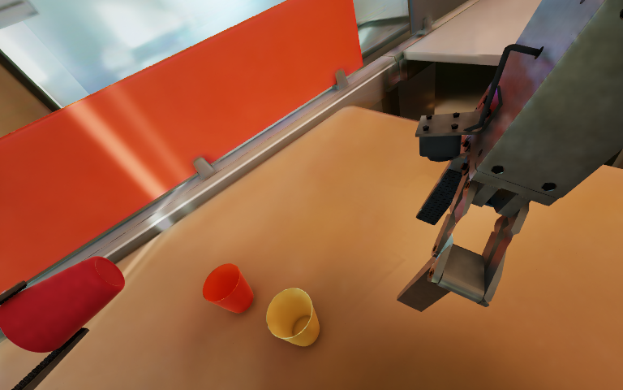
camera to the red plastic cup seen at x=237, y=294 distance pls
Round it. 0.47 meters.
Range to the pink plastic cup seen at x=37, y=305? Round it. The pink plastic cup seen at x=37, y=305 sits about 0.26 meters away.
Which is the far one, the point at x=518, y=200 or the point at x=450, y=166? the point at x=450, y=166
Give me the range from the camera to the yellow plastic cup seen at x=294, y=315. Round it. Looks like 0.46 meters.
